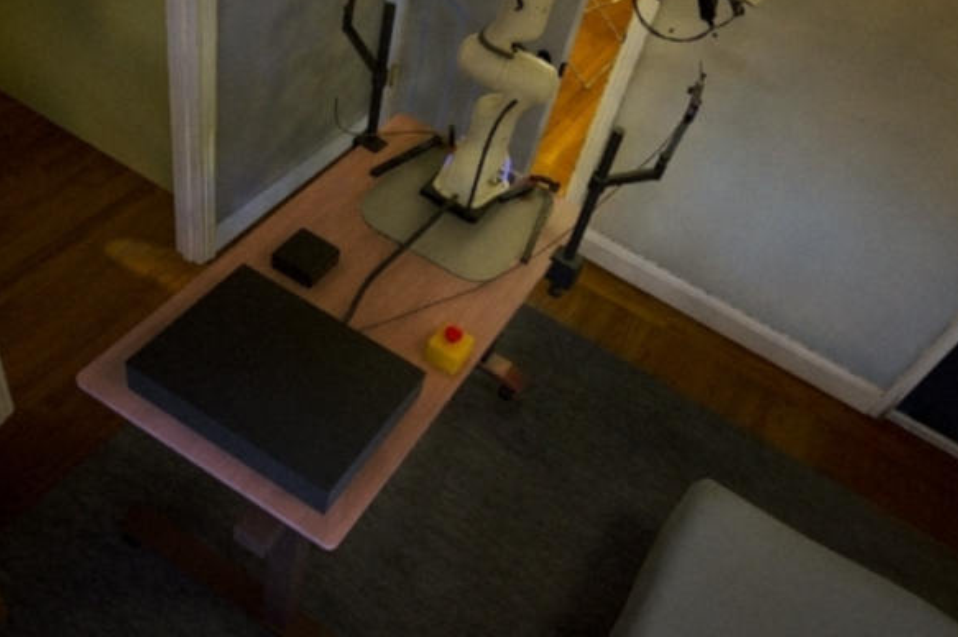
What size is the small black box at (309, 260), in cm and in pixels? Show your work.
Actual size ≈ 12.1 cm
Opposite edges: (282, 244), (328, 271)
Size in the image = √((328 − 282)² + (271 − 244)²) = 53 px
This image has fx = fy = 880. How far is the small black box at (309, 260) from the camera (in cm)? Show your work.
Depth = focal length × actual size ÷ size in the image = 880 × 12.1 ÷ 53 = 200.9 cm
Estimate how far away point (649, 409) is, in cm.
304.6
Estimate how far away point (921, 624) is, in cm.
208.1
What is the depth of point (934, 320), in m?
2.93
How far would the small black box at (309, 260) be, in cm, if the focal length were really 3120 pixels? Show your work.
Depth = focal length × actual size ÷ size in the image = 3120 × 12.1 ÷ 53 = 712.3 cm
